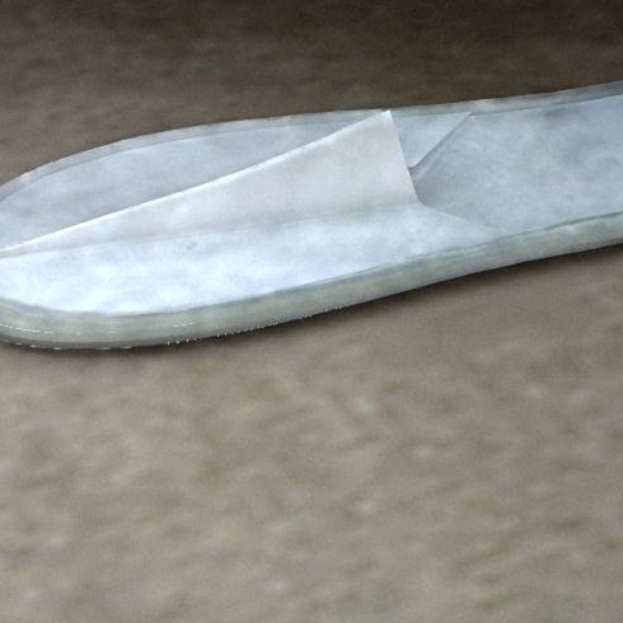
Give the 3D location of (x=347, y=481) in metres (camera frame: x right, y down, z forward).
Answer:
(0.010, 0.045, 0.824)

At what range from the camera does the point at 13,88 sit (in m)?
1.01

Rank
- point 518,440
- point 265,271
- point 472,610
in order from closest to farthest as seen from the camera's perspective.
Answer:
point 472,610 → point 518,440 → point 265,271

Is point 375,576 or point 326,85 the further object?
point 326,85

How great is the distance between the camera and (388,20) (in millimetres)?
1025

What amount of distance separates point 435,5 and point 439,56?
33 mm

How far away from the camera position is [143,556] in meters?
0.81

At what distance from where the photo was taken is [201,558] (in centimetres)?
80.4

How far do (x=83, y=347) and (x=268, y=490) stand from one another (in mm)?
87

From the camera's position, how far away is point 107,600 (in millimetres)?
794

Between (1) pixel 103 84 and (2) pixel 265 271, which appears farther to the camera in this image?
(1) pixel 103 84

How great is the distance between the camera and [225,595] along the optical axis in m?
0.79

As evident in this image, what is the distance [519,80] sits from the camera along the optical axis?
0.98 meters

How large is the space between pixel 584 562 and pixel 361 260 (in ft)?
0.46

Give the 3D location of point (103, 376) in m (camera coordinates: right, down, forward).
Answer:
(-0.058, 0.018, 0.876)

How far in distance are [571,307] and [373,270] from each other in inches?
2.23

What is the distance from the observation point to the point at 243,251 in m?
0.90
